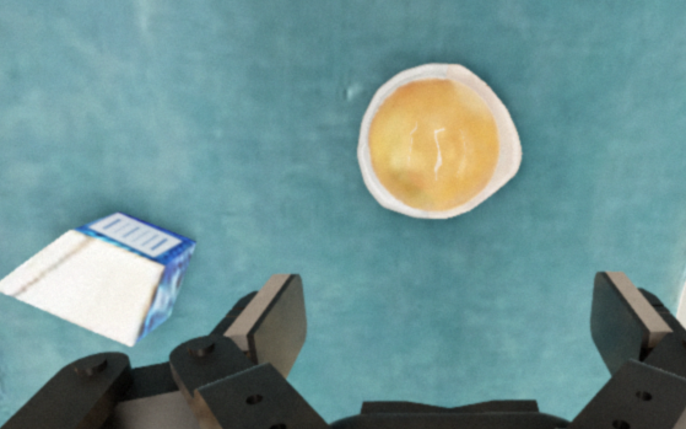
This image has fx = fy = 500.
Prompt: Where along the depth axis is point (309, 290), counting from the camera?
Response: Maybe 34.5 cm.

Prompt: Find the depth of point (298, 343).
Response: Maybe 14.7 cm.

Prompt: Along the viewing direction, how far away is point (539, 149)?
Response: 28.9 cm from the camera.

Prompt: Please report the distance between the lens and point (504, 320).
Response: Estimated at 32.5 cm.

Prompt: Compute the norm of the vector from point (504, 320) to point (298, 343).
Response: Somewhere around 22.0 cm.

Prompt: Quick one: depth of point (280, 389)?
Response: Roughly 8.4 cm.

